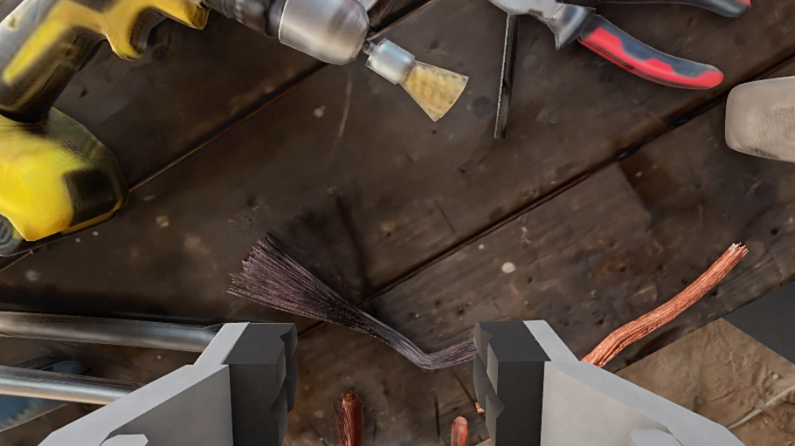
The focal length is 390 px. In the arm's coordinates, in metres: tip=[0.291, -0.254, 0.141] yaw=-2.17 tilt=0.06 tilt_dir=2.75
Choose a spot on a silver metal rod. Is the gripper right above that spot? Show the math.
Silver metal rod: pixel (104, 392)
Where the gripper would land: (377, 176)
Gap right in the image ≈ -0.183 m
Gap up in the image ≈ -0.140 m
Image right, in the arm's axes = (cos(yaw), sin(yaw)) = (cos(-2.17), sin(-2.17)) = (-0.564, -0.826)
Image up, in the arm's axes = (-sin(yaw), cos(yaw)) = (0.826, -0.564)
Move = gap right * image right + gap up * image up = -0.183 * (-0.564, -0.826) + (-0.140) * (0.826, -0.564) = (-0.012, 0.230) m
Target = tip + move = (0.291, -0.254) + (-0.012, 0.230) = (0.279, -0.024) m
Length of the move = sqrt((-0.012)^2 + 0.230^2) = 0.230 m
Lined up (within 0.02 m)? 0.230 >= 0.02, so no
